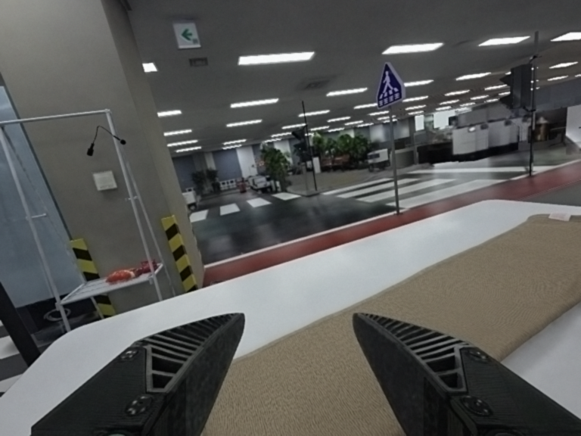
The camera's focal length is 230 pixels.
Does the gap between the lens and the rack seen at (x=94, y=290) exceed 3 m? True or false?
false
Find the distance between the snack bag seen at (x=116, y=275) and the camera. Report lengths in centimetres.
157.0 cm
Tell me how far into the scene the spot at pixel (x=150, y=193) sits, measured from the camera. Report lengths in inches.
70.6 in
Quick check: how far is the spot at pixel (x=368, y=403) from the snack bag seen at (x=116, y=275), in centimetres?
185.0 cm
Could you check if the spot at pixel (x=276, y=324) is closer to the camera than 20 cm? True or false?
false
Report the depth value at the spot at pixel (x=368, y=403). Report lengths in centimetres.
22.0 cm
